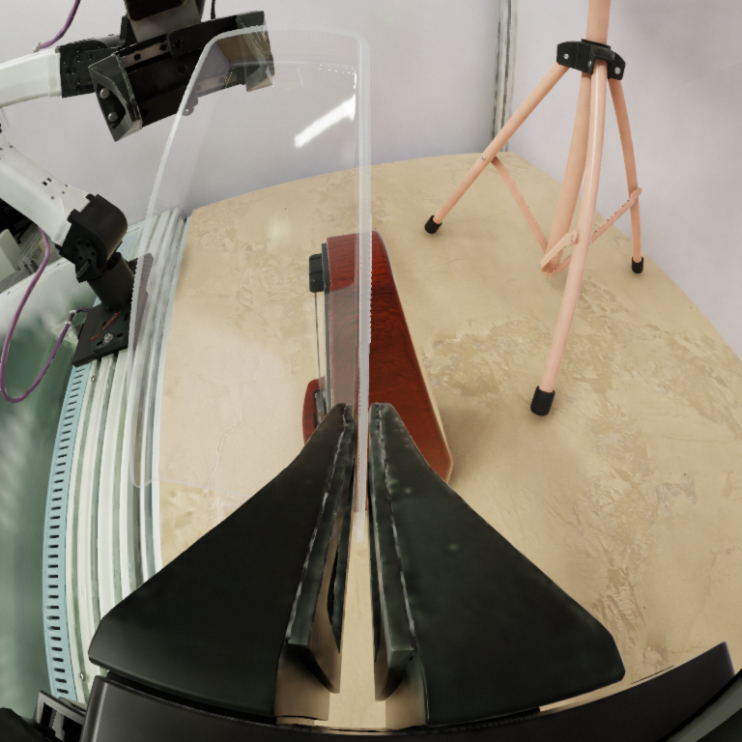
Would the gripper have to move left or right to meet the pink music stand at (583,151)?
right
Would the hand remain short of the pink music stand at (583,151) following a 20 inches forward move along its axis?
no
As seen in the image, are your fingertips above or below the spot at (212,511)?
above
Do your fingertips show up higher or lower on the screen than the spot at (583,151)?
lower
